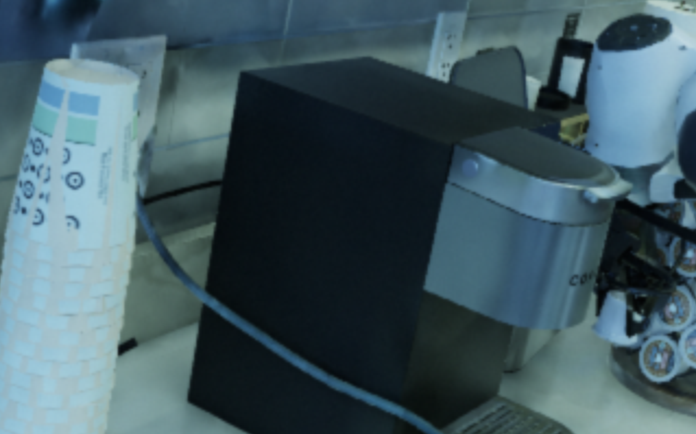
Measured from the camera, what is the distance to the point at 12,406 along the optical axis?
91.7 cm

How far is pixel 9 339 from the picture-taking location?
90.6 centimetres

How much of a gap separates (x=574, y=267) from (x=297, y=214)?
0.254m

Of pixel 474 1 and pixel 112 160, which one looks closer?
pixel 112 160

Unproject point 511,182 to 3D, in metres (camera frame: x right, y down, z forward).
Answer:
(0.128, -0.027, 1.004)

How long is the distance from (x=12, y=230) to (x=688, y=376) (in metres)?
0.850

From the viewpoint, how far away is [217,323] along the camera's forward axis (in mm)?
1211

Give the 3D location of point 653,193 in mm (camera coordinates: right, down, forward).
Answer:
(299, -23, 1242)

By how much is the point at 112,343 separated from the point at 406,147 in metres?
0.286

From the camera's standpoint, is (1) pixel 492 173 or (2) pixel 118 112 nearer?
(2) pixel 118 112

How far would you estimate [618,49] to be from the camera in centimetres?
117.0

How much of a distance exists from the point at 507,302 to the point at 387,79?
0.288 m

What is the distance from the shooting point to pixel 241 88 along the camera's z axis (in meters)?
1.146

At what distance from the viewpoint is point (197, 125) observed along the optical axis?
4.402 feet

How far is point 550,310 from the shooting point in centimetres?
102.9

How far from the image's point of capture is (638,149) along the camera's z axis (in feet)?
3.993
